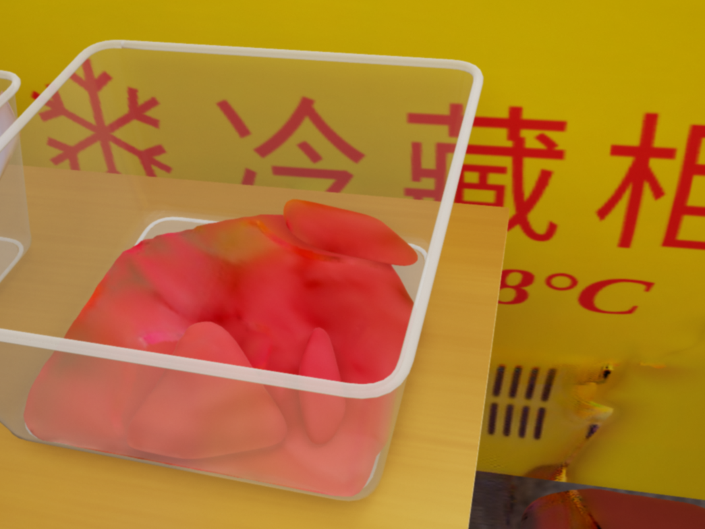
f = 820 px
Compute the depth of the spot at [218, 262] in camera coordinates.
A) 61.5 cm
B) 124.5 cm
A) 61.5 cm
Report the point-to-point distance between the clear bin located at [94, 190] and the spot at [368, 229].
A) 40.1 cm
B) 20.8 cm
B) 20.8 cm
depth from camera for the spot at [312, 208]
A) 62.8 cm
B) 130.7 cm
A) 62.8 cm
Estimate how far from the lens the clear bin located at [94, 190] is.
A) 33.3 cm
B) 61.7 cm
C) 18.0 cm
B) 61.7 cm
In three-dimensional space, how far apart are the spot at [260, 293] and the spot at [218, 262]?
A) 10.7 cm
B) 4.9 cm
B) 4.9 cm
How far off is the spot at [291, 330] from the spot at [340, 339]?
A) 6.1 cm
B) 2.0 cm
C) 1.1 cm
D) 3.5 cm
D) 3.5 cm
30 cm — is the spot at [340, 339] closer than that to the camera?
A) No
B) Yes
A) No
